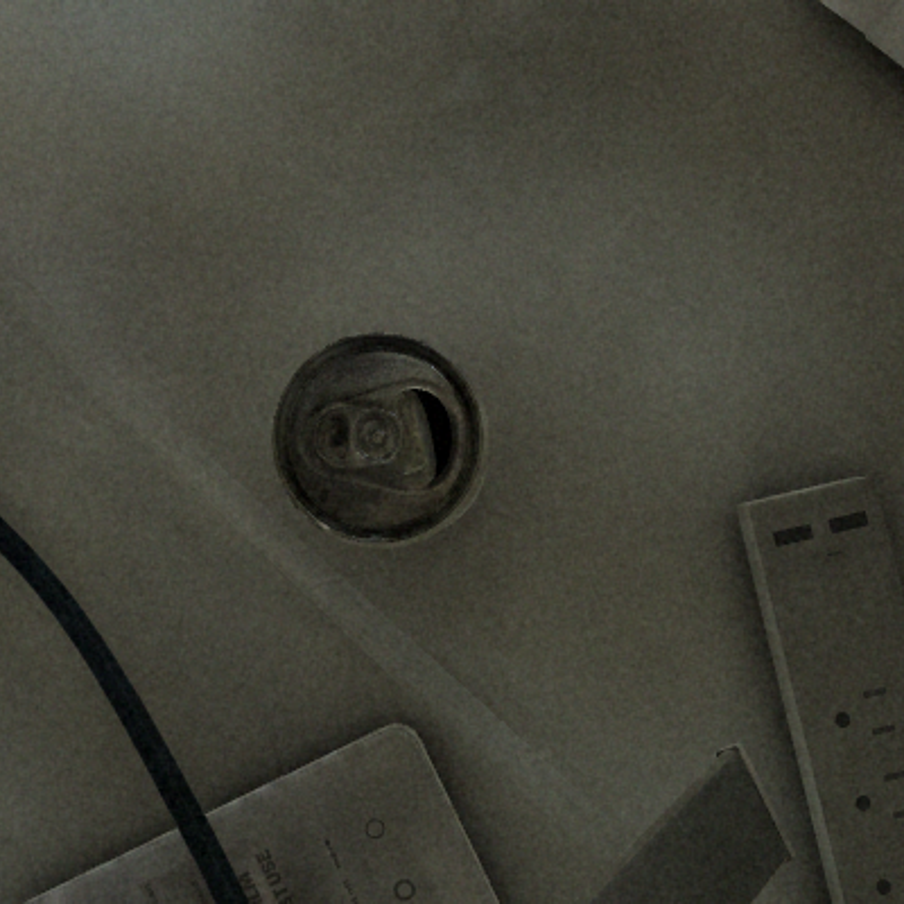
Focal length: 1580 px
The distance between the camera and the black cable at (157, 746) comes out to 46.1cm.
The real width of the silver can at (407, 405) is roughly 5.7cm.
